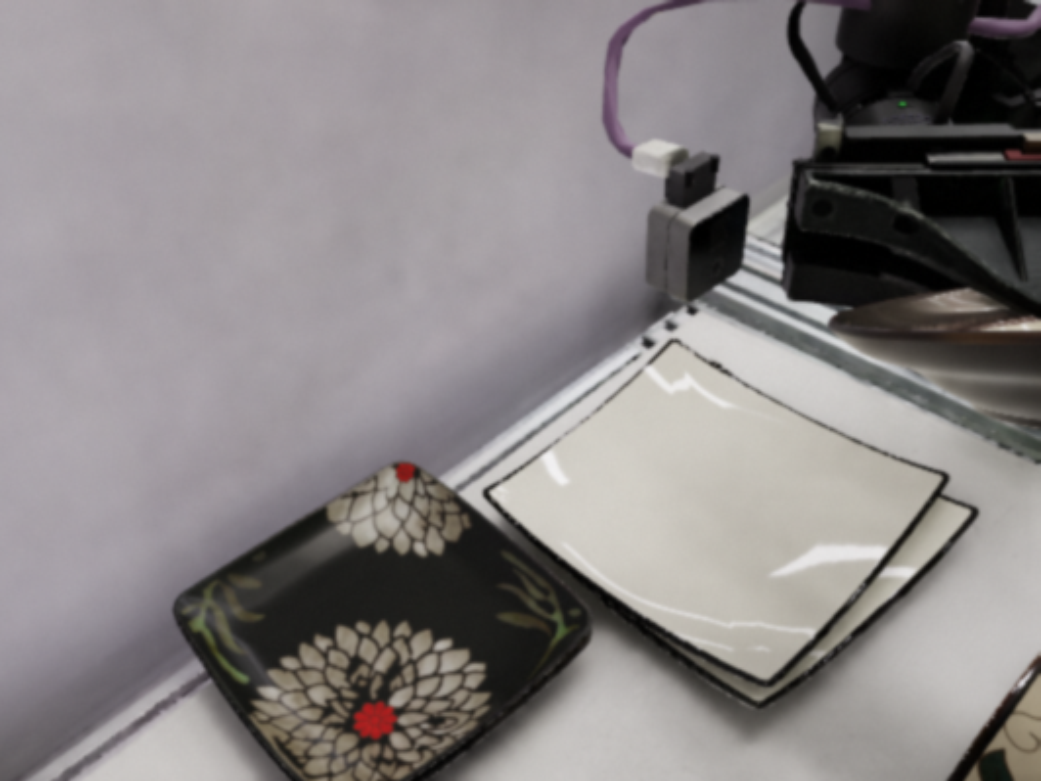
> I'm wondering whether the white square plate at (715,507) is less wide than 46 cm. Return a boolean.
True
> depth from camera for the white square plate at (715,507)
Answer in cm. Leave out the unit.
69.6
